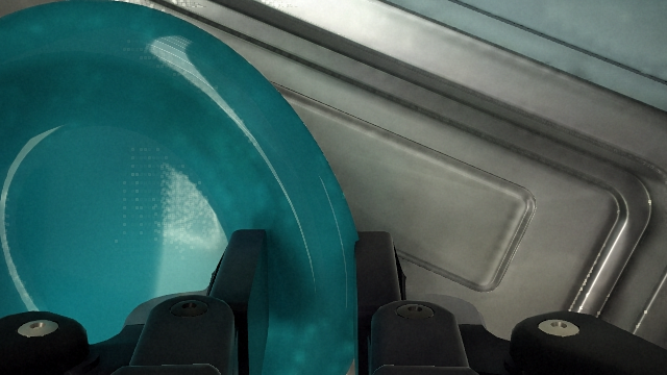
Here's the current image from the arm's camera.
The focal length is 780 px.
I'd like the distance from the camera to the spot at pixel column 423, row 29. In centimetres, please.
15.4 centimetres
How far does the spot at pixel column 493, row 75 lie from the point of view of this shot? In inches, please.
6.0 inches
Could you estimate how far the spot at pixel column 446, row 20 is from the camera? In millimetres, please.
156 millimetres
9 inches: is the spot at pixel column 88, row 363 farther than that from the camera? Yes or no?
No
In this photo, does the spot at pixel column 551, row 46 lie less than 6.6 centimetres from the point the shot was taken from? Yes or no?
No
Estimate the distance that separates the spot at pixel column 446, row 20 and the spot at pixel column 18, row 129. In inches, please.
3.5 inches
